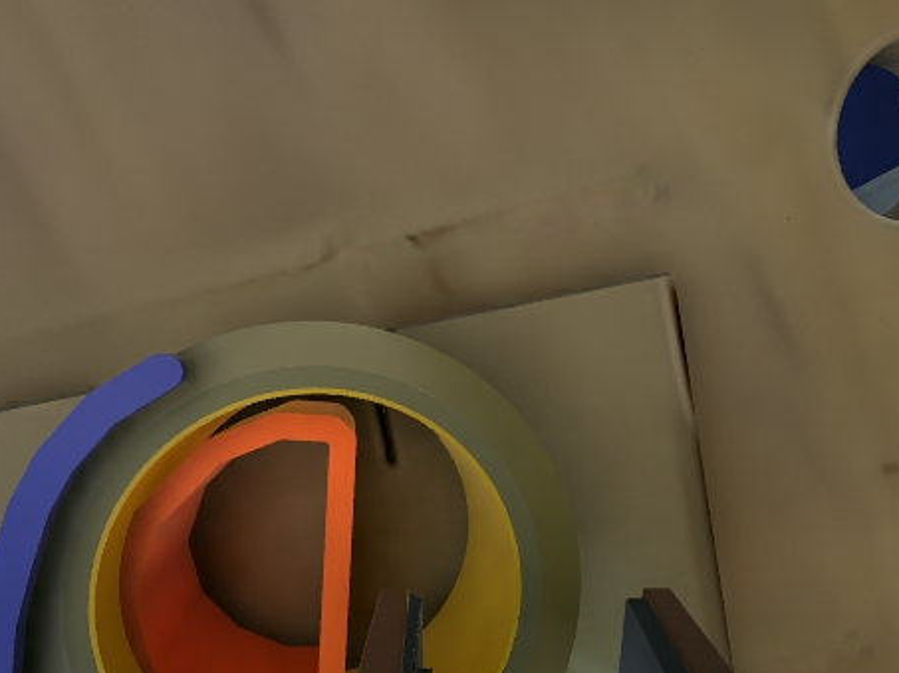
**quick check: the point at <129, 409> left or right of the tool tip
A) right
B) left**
B

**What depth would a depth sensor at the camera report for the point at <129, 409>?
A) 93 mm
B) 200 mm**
A

